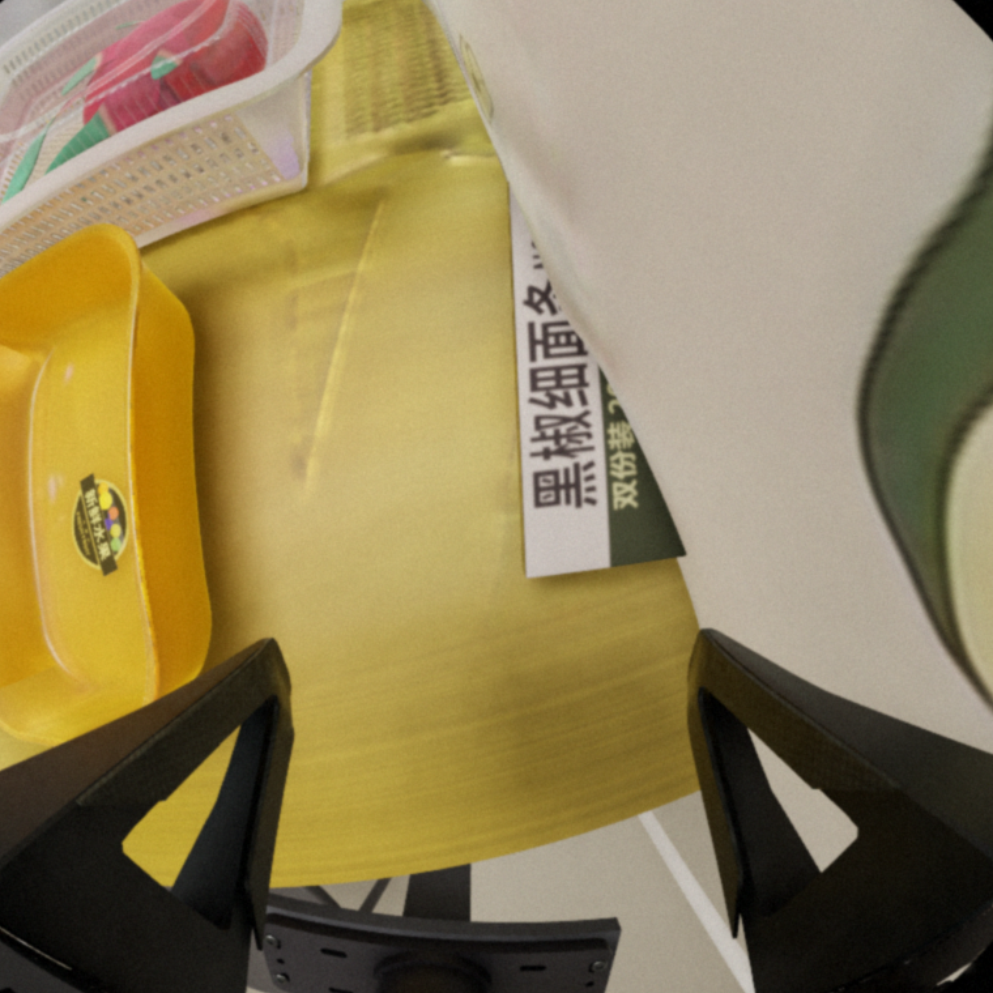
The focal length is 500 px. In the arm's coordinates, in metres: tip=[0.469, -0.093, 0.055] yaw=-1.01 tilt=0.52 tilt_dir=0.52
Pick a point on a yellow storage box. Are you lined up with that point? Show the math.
Yellow storage box: at (103, 386)
Spot straight below the gripper: (481, 594)
Gap right in the picture ≈ -0.207 m
Gap up in the picture ≈ 0.107 m
Picture right, in the arm's axes = (cos(yaw), sin(yaw)) = (cos(-1.01), sin(-1.01)) = (0.532, -0.847)
Picture up, in the arm's axes = (-sin(yaw), cos(yaw)) = (0.847, 0.532)
Move = gap right × picture right + gap up × picture up = -0.207 × (0.532, -0.847) + 0.107 × (0.847, 0.532) = (-0.019, 0.232) m
Goal = tip + move = (0.469, -0.093) + (-0.019, 0.232) = (0.450, 0.139) m
Length of the move = √((-0.019)² + 0.232²) = 0.233 m
Lined up (within 0.02 m)? 0.233 ≥ 0.02, so no
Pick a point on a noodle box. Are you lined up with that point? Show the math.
Noodle box: at (558, 386)
Spot straight below the gripper: (481, 594)
Gap right in the picture ≈ 0.031 m
Gap up in the picture ≈ 0.081 m
Picture right, in the arm's axes = (cos(yaw), sin(yaw)) = (cos(-1.01), sin(-1.01)) = (0.532, -0.847)
Picture up, in the arm's axes = (-sin(yaw), cos(yaw)) = (0.847, 0.532)
Move = gap right × picture right + gap up × picture up = 0.031 × (0.532, -0.847) + 0.081 × (0.847, 0.532) = (0.085, 0.017) m
Goal = tip + move = (0.469, -0.093) + (0.085, 0.017) = (0.554, -0.076) m
Length of the move = √(0.085² + 0.017²) = 0.087 m
Lined up (within 0.02 m)? 0.087 ≥ 0.02, so no
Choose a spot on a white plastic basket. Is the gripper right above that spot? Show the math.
White plastic basket: at (273, 165)
Spot straight below the gripper: (481, 594)
Gap right in the picture ≈ -0.098 m
Gap up in the picture ≈ 0.201 m
Picture right, in the arm's axes = (cos(yaw), sin(yaw)) = (cos(-1.01), sin(-1.01)) = (0.532, -0.847)
Picture up, in the arm's axes = (-sin(yaw), cos(yaw)) = (0.847, 0.532)
Move = gap right × picture right + gap up × picture up = -0.098 × (0.532, -0.847) + 0.201 × (0.847, 0.532) = (0.118, 0.190) m
Goal = tip + move = (0.469, -0.093) + (0.118, 0.190) = (0.587, 0.097) m
Length of the move = √(0.118² + 0.190²) = 0.224 m
Lined up (within 0.02 m)? 0.224 ≥ 0.02, so no
